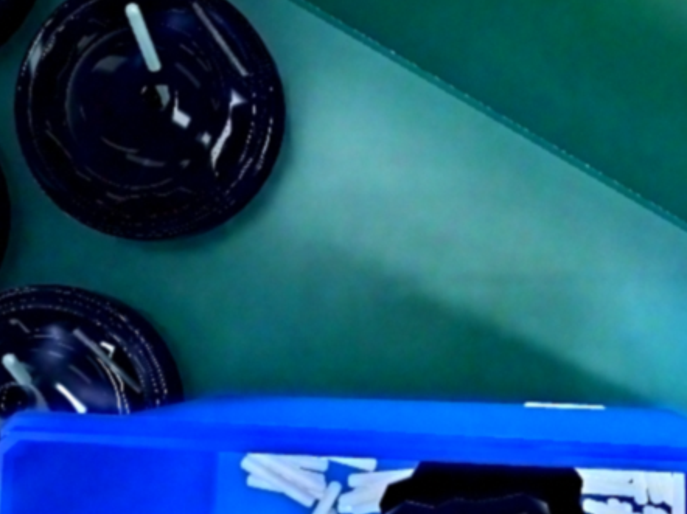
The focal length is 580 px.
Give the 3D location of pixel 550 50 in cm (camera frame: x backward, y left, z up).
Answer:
(-16.7, -6.3, 6.0)

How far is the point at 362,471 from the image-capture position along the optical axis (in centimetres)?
13.6

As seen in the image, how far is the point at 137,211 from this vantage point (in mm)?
155

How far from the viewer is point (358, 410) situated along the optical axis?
0.393 feet

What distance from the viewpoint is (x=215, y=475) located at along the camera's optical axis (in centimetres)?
14.3

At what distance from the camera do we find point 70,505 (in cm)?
9.5

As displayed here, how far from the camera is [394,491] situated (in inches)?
4.62

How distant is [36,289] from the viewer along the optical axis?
0.149 m

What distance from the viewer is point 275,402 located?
13.1cm

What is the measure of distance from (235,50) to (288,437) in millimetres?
106

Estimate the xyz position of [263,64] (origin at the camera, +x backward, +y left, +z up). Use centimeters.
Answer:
(-14.5, 1.5, 4.3)

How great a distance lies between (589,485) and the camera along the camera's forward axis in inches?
4.68

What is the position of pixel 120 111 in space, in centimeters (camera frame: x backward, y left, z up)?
(-14.6, 4.6, 3.1)
